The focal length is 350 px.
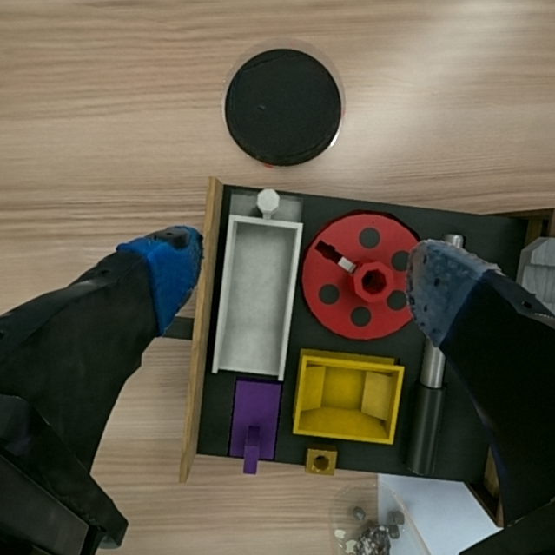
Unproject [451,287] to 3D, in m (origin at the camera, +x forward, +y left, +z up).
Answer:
(0.095, -0.047, -0.003)

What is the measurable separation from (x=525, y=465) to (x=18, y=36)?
359 mm

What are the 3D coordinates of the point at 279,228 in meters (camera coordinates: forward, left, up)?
(0.215, -0.001, 0.030)

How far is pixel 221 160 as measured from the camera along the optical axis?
0.837 ft

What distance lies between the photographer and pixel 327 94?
0.248 meters

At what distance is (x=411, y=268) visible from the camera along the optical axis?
0.373ft

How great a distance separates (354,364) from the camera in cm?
20.9

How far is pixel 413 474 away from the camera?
23.3cm

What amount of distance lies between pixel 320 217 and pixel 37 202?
20.9 cm

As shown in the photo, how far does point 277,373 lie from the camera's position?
21.2cm

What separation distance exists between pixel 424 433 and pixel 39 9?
1.256 ft

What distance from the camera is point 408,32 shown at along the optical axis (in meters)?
0.245

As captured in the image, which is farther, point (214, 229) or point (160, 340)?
point (160, 340)

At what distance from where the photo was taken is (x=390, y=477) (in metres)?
0.286

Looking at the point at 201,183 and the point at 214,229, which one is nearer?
the point at 214,229

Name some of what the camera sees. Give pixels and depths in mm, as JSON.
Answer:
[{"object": "flywheel", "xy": [386, 294], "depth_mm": 194}, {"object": "petri dish", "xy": [269, 88], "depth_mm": 247}, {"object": "shaft", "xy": [420, 458], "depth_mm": 216}, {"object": "hopper", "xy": [386, 391], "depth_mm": 220}, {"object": "purple plate", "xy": [251, 427], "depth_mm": 225}, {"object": "pan", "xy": [254, 300], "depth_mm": 220}]

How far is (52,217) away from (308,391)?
0.730 ft

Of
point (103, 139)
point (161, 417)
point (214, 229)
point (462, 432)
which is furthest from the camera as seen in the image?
point (161, 417)
